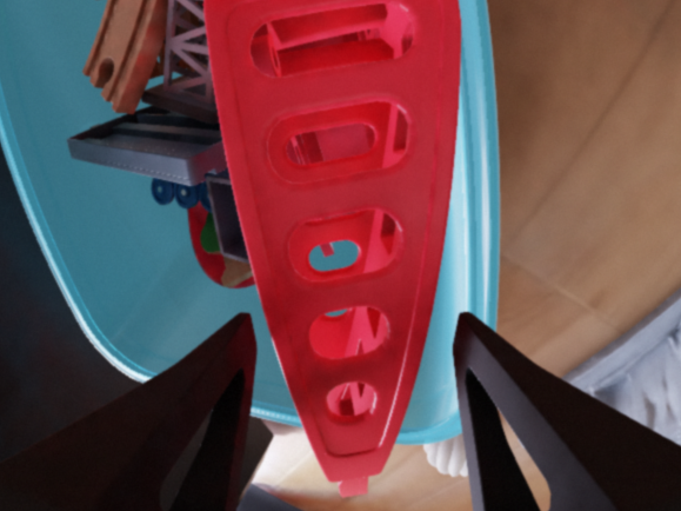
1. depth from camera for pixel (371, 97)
Roughly 7.2 cm.
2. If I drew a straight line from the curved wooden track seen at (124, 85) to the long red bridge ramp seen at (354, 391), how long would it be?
Roughly 15.6 cm.
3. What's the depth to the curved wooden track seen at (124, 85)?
Roughly 15.7 cm.
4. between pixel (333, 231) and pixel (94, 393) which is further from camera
Pixel (94, 393).
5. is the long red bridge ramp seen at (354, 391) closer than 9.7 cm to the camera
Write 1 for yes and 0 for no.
0
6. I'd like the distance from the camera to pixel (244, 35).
Roughly 6.8 cm.
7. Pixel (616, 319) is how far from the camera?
Roughly 25.2 cm.
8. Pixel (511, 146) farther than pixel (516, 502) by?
Roughly 14.0 cm.
